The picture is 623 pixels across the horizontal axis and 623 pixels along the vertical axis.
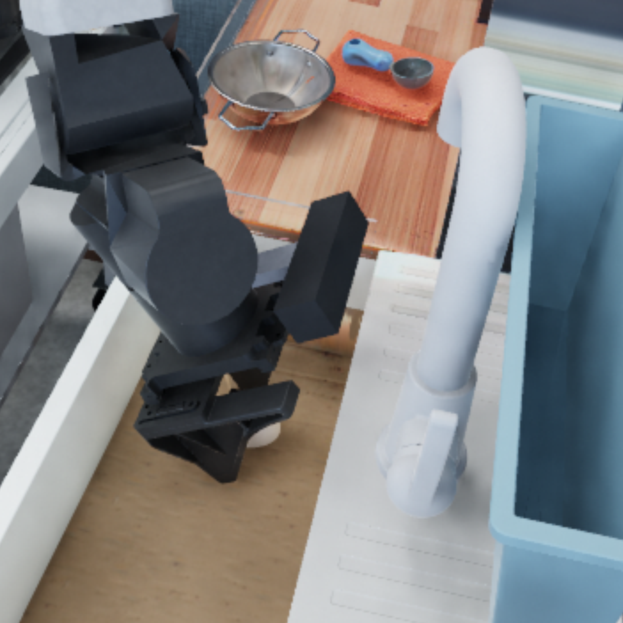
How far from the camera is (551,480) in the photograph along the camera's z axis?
1.542ft

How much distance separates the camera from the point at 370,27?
85.0 cm

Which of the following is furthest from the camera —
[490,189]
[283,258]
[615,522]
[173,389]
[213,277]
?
[173,389]

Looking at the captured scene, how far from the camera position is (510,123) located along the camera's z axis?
1.262 ft

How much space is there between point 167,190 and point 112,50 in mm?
86

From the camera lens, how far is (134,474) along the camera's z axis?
0.633 m

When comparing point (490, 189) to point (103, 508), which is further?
point (103, 508)

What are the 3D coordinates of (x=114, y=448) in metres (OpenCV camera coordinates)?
(-0.127, 0.088, 0.647)

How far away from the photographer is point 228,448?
0.599 metres

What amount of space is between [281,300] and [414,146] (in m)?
0.279

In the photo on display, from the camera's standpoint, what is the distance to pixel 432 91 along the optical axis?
77.3 centimetres

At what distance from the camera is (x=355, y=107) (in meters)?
0.752

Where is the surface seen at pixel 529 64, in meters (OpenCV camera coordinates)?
(0.123, -0.139, 0.528)

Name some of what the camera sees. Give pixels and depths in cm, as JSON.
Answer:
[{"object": "silver metal container", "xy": [263, 96], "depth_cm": 75.9}, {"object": "tap lever", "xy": [430, 473], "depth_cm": 43.4}, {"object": "tap spout", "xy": [476, 258], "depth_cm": 40.7}]

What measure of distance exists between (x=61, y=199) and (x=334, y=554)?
2.570 ft

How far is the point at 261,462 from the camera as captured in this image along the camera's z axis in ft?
2.129

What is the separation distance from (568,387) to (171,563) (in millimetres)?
256

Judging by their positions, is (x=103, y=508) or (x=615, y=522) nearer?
(x=615, y=522)
